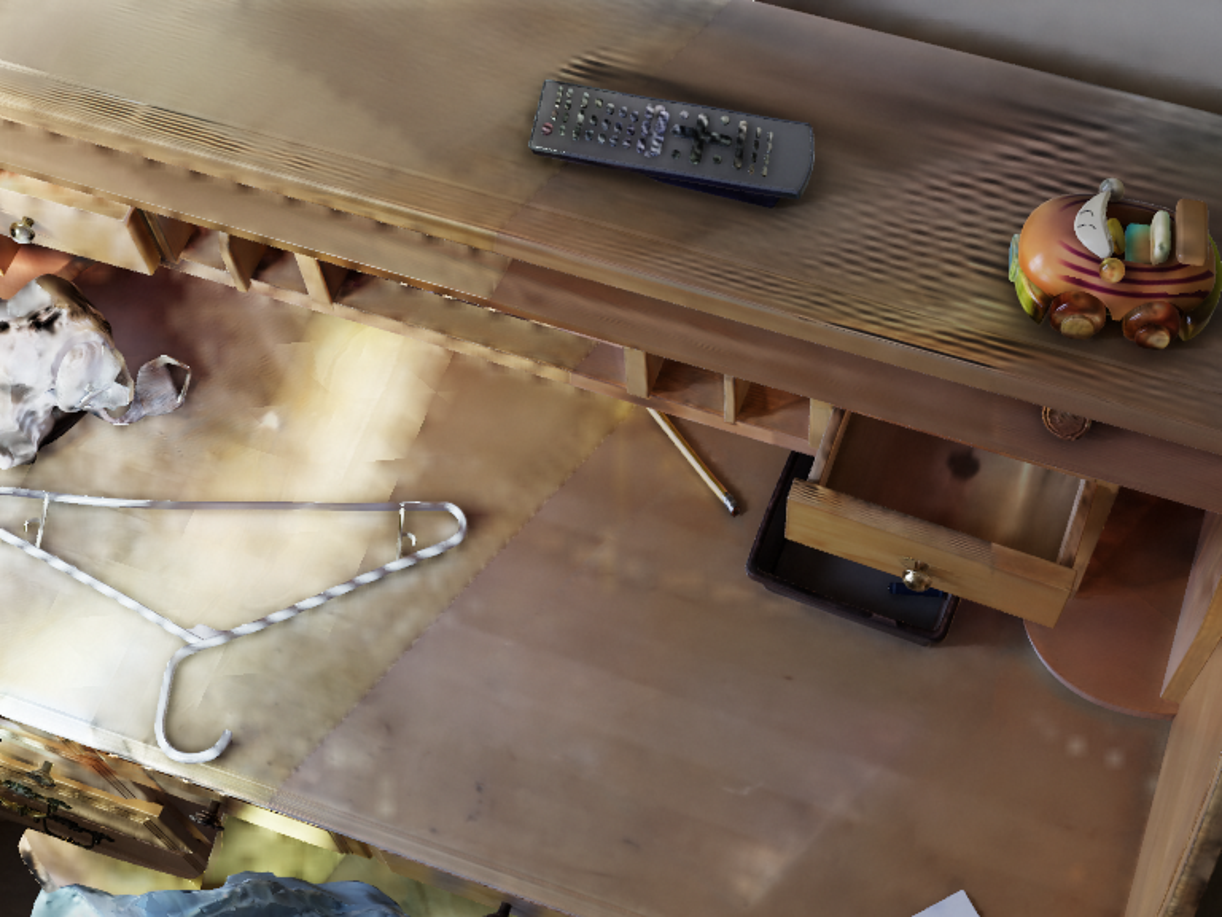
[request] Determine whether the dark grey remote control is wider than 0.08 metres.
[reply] No
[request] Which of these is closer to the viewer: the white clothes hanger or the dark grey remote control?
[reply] The dark grey remote control
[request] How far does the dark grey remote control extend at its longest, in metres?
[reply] About 0.19 metres
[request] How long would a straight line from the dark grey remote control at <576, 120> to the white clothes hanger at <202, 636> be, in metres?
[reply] About 0.58 metres
